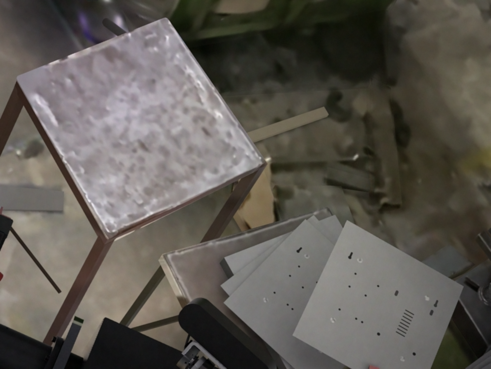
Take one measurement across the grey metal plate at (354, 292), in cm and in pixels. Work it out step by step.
Physical size ≈ 26.0 cm
Edges: (318, 280), (442, 338)
Apparent size = √((442 − 318)² + (338 − 280)²) = 137 px
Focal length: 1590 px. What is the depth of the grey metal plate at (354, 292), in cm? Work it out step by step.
Distance from the camera = focal length × physical size / apparent size = 1590 × 26.0 / 137 = 301.8 cm
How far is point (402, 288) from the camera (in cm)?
302.2
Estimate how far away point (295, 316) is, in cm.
317.1
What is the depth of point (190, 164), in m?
3.288
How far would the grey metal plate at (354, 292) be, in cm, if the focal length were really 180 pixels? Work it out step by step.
Distance from the camera = focal length × physical size / apparent size = 180 × 26.0 / 137 = 34.2 cm
